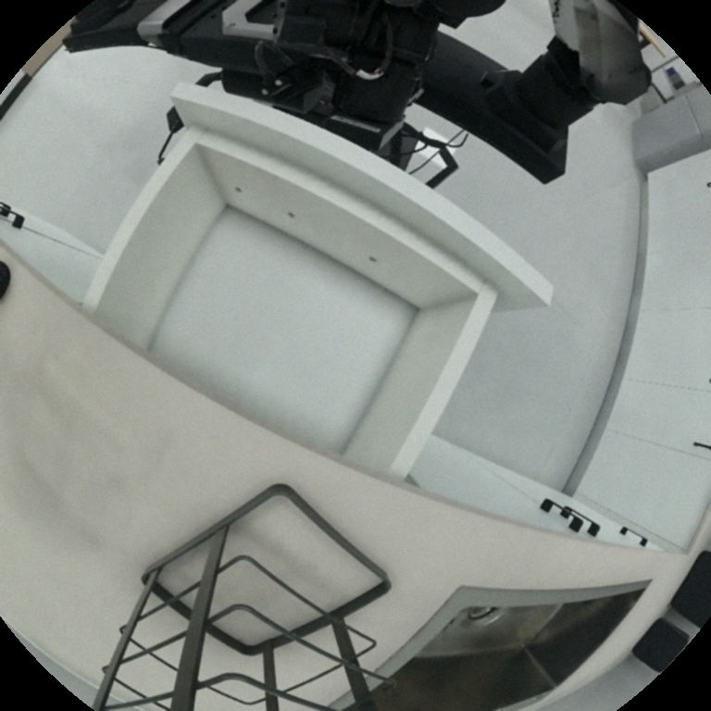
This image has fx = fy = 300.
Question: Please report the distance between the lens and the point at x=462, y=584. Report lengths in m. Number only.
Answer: 0.195

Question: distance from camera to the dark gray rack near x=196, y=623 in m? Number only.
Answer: 0.073

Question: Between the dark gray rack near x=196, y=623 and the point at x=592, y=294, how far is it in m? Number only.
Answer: 1.698

